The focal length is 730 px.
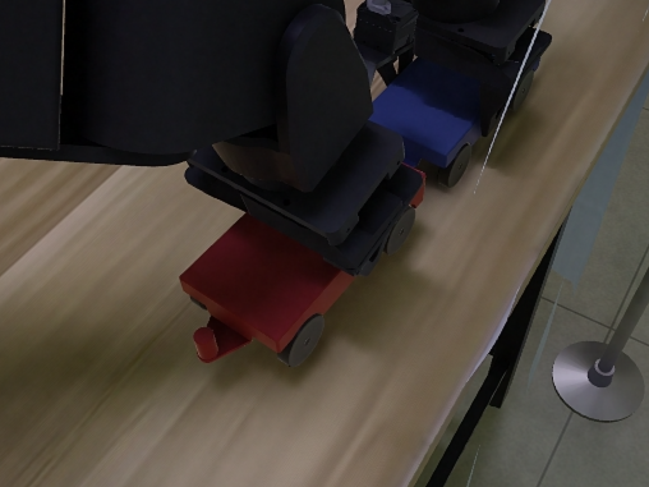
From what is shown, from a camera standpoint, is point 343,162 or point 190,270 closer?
point 343,162

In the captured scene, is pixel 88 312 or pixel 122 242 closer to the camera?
pixel 88 312

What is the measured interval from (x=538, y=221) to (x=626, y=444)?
0.81 metres

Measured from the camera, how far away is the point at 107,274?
0.50 m

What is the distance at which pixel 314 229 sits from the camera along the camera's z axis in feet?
1.15

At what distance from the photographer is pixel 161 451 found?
1.366ft

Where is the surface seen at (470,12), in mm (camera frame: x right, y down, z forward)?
(90, -143, 451)

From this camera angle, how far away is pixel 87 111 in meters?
0.25

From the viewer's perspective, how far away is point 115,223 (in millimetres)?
525

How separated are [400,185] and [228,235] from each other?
0.11 meters

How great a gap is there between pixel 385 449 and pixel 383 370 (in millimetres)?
50

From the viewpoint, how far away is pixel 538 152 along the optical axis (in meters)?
0.55

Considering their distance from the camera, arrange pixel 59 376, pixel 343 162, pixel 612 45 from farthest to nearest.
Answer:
1. pixel 612 45
2. pixel 59 376
3. pixel 343 162

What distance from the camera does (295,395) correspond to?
43.5 centimetres

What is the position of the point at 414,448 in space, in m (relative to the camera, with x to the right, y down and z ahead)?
(0.051, 0.115, 0.412)

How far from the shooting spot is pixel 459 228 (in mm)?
510

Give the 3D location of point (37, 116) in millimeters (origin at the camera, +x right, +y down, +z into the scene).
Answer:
(-92, -40, 233)

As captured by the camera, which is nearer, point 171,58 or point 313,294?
point 171,58

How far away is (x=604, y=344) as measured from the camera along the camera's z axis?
1.28 meters

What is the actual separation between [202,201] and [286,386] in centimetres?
16.5

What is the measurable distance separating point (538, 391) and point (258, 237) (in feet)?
3.07

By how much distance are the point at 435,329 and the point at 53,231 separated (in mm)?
278

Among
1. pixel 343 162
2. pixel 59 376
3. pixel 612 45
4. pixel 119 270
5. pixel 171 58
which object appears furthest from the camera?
pixel 612 45
